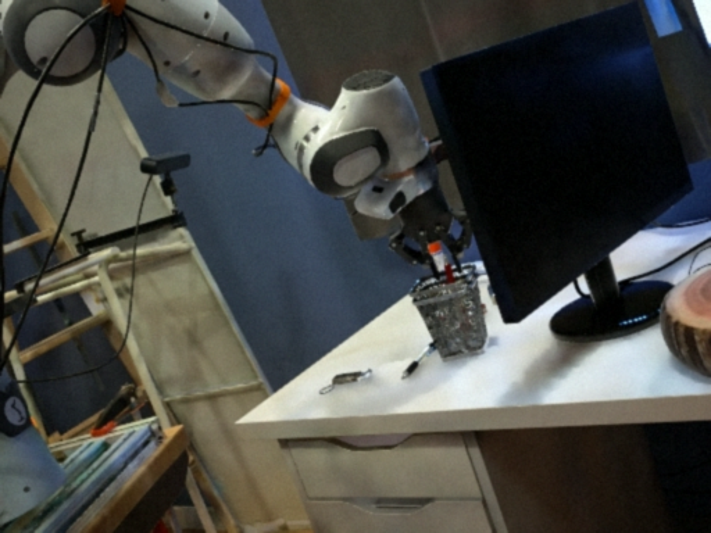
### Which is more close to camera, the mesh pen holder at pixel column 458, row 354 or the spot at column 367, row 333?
The mesh pen holder at pixel column 458, row 354

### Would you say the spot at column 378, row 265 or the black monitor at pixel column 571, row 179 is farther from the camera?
The spot at column 378, row 265

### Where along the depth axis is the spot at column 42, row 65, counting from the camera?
Roughly 0.85 m

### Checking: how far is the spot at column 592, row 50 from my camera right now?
Roughly 1.21 m

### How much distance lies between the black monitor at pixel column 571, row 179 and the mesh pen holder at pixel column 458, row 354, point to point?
Roughly 0.33 m

